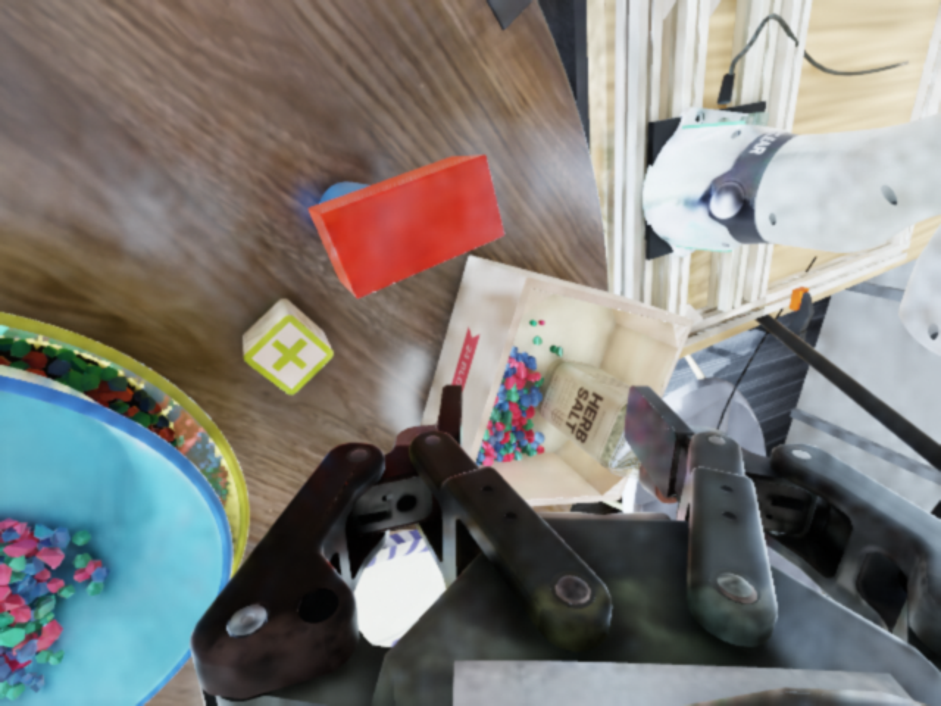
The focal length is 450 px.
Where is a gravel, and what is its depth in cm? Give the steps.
Pixel: (15, 658)
Edge pixels: (37, 525), (37, 692)
Apparent size = 692 - 525 = 167 px
Physical size ~ 6.3 cm
Depth = focal length * physical size / apparent size = 450 * 6.3 / 167 = 17.0 cm
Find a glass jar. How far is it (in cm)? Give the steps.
Pixel: (590, 424)
Edge pixels: (576, 444), (625, 384)
Apparent size = sqrt((625 - 576)**2 + (444 - 384)**2) = 77 px
Physical size ~ 5.1 cm
Depth = focal length * physical size / apparent size = 450 * 5.1 / 77 = 29.8 cm
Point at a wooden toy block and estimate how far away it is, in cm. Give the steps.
Pixel: (303, 347)
Edge pixels: (258, 320), (313, 375)
Apparent size = sqrt((313 - 258)**2 + (375 - 320)**2) = 78 px
Physical size ~ 3.8 cm
Depth = focal length * physical size / apparent size = 450 * 3.8 / 78 = 21.9 cm
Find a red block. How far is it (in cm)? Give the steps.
Pixel: (453, 218)
Edge pixels: (327, 255), (495, 194)
Apparent size = sqrt((495 - 327)**2 + (255 - 194)**2) = 179 px
Physical size ~ 6.2 cm
Depth = focal length * physical size / apparent size = 450 * 6.2 / 179 = 15.6 cm
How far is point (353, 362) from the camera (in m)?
0.256
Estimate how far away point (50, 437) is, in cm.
17.8
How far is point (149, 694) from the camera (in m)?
0.177
